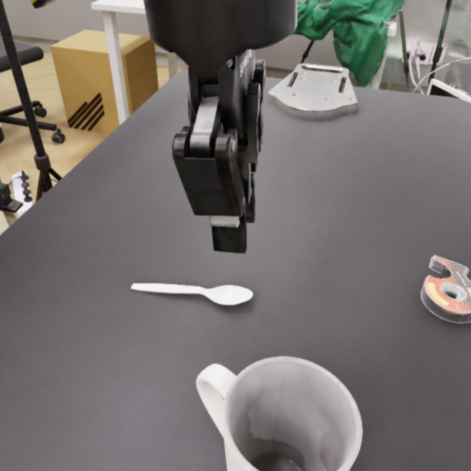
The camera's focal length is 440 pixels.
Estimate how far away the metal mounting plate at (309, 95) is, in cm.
96.7
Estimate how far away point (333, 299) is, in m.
0.515
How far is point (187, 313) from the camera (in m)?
0.496
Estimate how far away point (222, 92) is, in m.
0.204
